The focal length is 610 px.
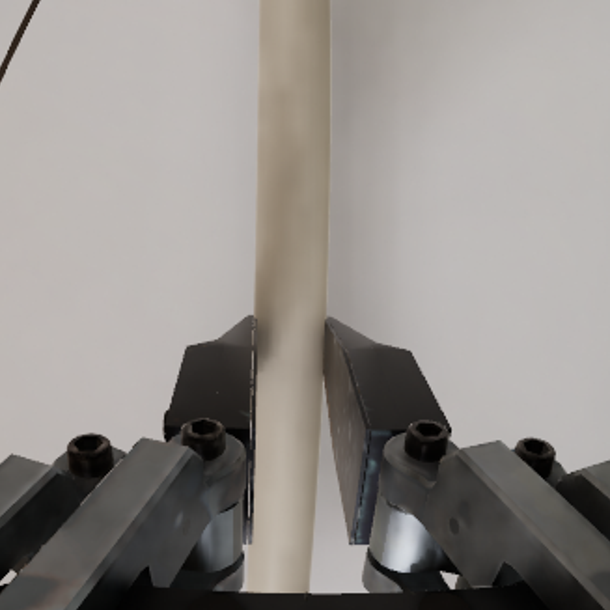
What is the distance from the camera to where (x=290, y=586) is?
0.131m

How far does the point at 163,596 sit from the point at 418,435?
0.116 feet

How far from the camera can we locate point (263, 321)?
0.125 meters

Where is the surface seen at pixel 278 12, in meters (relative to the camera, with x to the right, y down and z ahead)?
(-0.004, -0.061, 0.115)

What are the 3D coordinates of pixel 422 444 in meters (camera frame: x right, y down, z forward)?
(0.014, 0.016, 0.068)

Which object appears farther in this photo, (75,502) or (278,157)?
(278,157)

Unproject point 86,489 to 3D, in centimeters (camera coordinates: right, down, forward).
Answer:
(-2.3, 2.0, 5.9)

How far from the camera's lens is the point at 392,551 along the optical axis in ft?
0.235

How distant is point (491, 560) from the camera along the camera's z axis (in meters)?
0.053

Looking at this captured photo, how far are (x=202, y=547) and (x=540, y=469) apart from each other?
0.135 feet

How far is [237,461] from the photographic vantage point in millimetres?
67

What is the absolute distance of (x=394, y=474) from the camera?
0.068m

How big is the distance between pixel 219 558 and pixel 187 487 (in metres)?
0.019

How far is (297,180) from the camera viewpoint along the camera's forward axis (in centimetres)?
11.9

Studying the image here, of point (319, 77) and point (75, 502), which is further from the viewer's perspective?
point (319, 77)

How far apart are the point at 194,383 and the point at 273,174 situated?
51 millimetres

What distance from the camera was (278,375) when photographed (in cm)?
12.4

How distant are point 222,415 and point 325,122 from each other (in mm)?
69

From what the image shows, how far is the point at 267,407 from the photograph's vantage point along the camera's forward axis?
0.413 feet

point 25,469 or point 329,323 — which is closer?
point 25,469

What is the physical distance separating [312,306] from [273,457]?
0.033m
